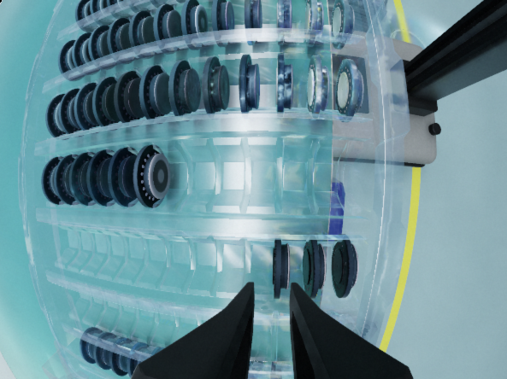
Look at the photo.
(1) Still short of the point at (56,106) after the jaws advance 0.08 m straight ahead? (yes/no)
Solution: no
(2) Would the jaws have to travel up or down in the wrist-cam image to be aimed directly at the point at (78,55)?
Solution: up
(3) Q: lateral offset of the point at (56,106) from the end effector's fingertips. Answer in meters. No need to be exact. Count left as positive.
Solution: 0.17
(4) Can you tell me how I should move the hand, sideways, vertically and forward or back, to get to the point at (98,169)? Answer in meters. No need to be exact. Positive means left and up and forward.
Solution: [0.11, 0.06, 0.03]
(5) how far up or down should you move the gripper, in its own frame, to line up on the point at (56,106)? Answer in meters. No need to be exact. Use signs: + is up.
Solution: 0.11
